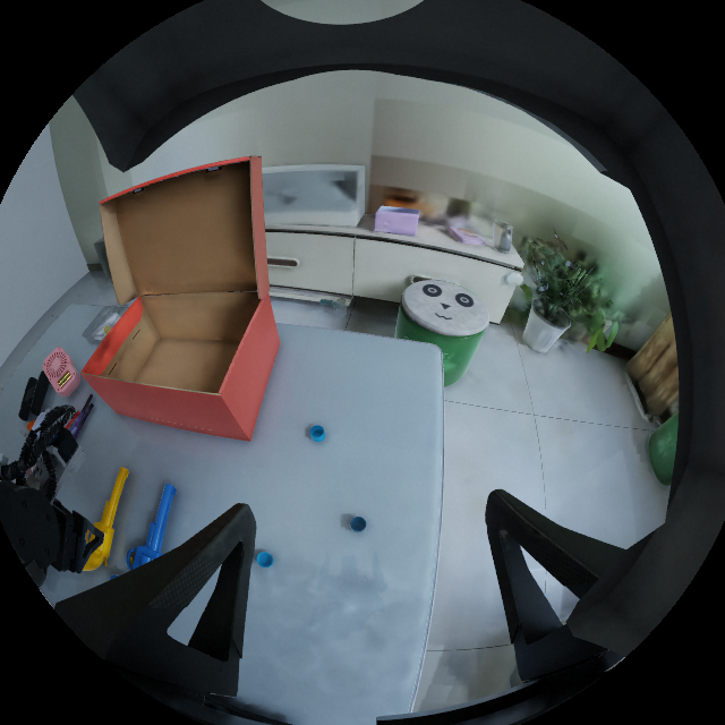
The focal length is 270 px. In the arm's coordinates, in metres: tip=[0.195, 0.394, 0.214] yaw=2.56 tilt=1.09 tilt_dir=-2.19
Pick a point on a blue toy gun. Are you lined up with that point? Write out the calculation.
Blue toy gun: at (153, 547)
Where the gripper would land, going straight down: (354, 548)
Gap right in the picture ~ -0.256 m
Gap up in the picture ~ -0.038 m
Picture right, in the arm's axes = (cos(yaw), sin(yaw)) = (cos(2.56), sin(2.56)) = (-0.836, 0.549)
Picture up, in the arm's axes = (-sin(yaw), cos(yaw)) = (-0.549, -0.836)
Move = gap right * picture right + gap up * picture up = -0.256 * (-0.836, 0.549) + (-0.038) * (-0.549, -0.836) = (0.235, -0.109) m
Goal = tip + move = (0.195, 0.394) + (0.235, -0.109) = (0.430, 0.285) m
Distance to move = sqrt(0.235**2 + (-0.109)**2) = 0.259 m
Lined up (within 0.02 m)? 0.259 >= 0.02, so no
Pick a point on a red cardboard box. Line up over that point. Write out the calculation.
Red cardboard box: at (215, 366)
Where the gripper would land, going straight down: (354, 548)
Gap right in the picture ~ -0.244 m
Gap up in the picture ~ 0.282 m
Picture right, in the arm's axes = (cos(yaw), sin(yaw)) = (cos(2.56), sin(2.56)) = (-0.836, 0.549)
Picture up, in the arm's axes = (-sin(yaw), cos(yaw)) = (-0.549, -0.836)
Move = gap right * picture right + gap up * picture up = -0.244 * (-0.836, 0.549) + 0.282 * (-0.549, -0.836) = (0.049, -0.370) m
Goal = tip + move = (0.195, 0.394) + (0.049, -0.370) = (0.244, 0.024) m
Distance to move = sqrt(0.049**2 + (-0.370)**2) = 0.373 m
Lined up already (within 0.02 m)? 0.373 >= 0.02, so no
